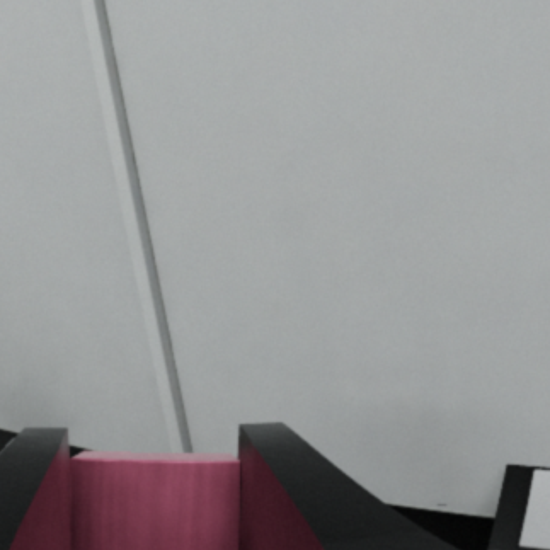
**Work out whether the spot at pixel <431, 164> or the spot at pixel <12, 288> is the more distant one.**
the spot at pixel <12, 288>

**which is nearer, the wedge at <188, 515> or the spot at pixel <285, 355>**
the wedge at <188, 515>

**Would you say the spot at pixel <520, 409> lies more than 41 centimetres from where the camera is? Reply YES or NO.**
YES

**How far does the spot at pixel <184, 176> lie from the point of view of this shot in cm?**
approximately 77.4 centimetres

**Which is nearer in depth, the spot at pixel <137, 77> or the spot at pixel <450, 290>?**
the spot at pixel <450, 290>

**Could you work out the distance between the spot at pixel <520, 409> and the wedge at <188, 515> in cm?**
approximately 63.4 centimetres

